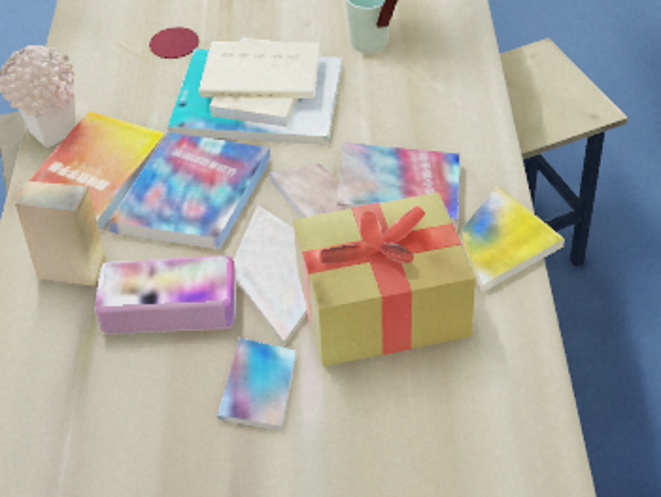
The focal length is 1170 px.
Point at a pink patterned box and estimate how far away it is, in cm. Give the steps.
Pixel: (140, 299)
Opposite edges: (96, 297), (235, 291)
Size in the image = √((235 - 96)² + (297 - 291)²) = 139 px
True size ≈ 18.7 cm
Distance = focal length × true size / size in the image = 1170 × 18.7 / 139 = 157.4 cm
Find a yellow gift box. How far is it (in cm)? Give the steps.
Pixel: (408, 282)
Opposite edges: (304, 294), (468, 260)
Size in the image = √((468 - 304)² + (294 - 260)²) = 167 px
True size ≈ 21.8 cm
Distance = focal length × true size / size in the image = 1170 × 21.8 / 167 = 152.7 cm
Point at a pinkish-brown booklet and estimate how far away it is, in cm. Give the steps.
Pixel: (310, 193)
Opposite edges: (281, 196), (337, 184)
Size in the image = √((337 - 281)² + (196 - 184)²) = 57 px
True size ≈ 8.7 cm
Distance = focal length × true size / size in the image = 1170 × 8.7 / 57 = 178.6 cm
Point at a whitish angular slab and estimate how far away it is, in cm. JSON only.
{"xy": [257, 278], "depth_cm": 163.1}
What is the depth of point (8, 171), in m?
2.258
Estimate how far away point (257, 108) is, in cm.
186.1
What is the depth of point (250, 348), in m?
1.541
